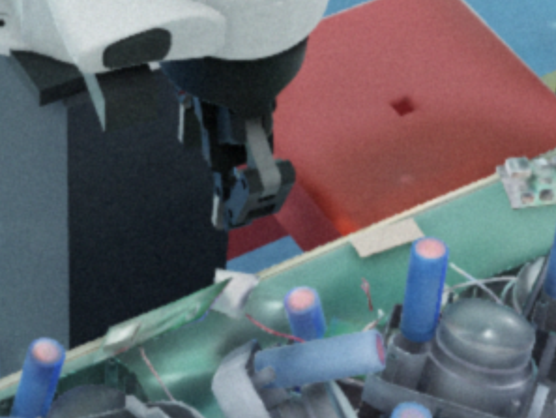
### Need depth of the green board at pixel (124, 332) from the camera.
~1115 millimeters.

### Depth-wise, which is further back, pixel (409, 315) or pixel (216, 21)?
Pixel (409, 315).

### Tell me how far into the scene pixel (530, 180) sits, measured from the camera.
~1254 millimeters.

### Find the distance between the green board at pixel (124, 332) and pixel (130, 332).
~4 millimeters.

